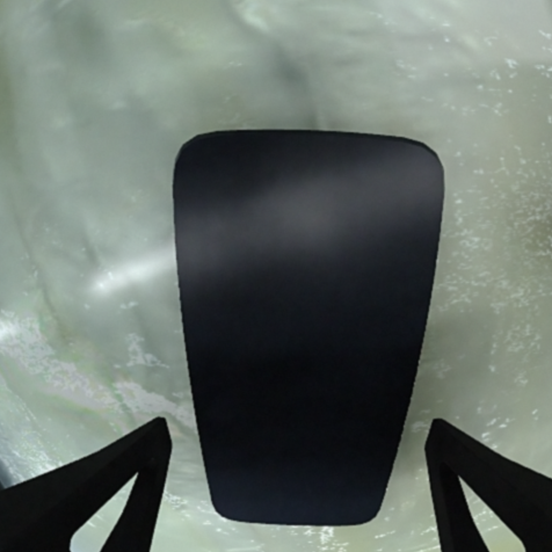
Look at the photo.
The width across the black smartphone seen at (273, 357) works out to 75 millimetres.
